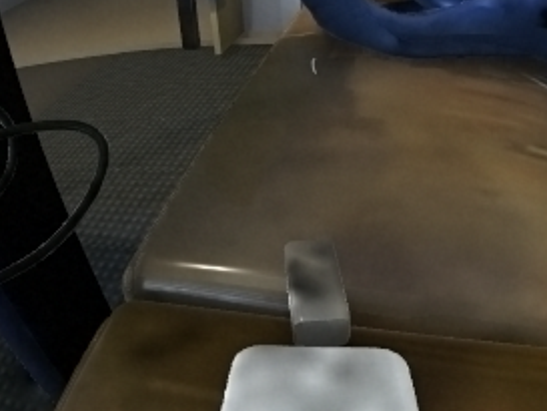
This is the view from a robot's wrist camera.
How far does the surface at (419, 319) sit from the surface at (417, 237)?
Answer:
about 0.049 m
How far back from the lens is the surface at (417, 237)?
Answer:
about 0.261 m
Depth of the surface at (447, 147) from the viewer?
Answer:
about 0.306 m
the depth at the surface at (209, 257)?
Answer:
about 0.265 m
Give me the depth of the surface at (101, 305).
Answer:
about 0.385 m
depth of the surface at (493, 63) relative to the surface at (431, 113), how much more
Answer:
about 0.089 m
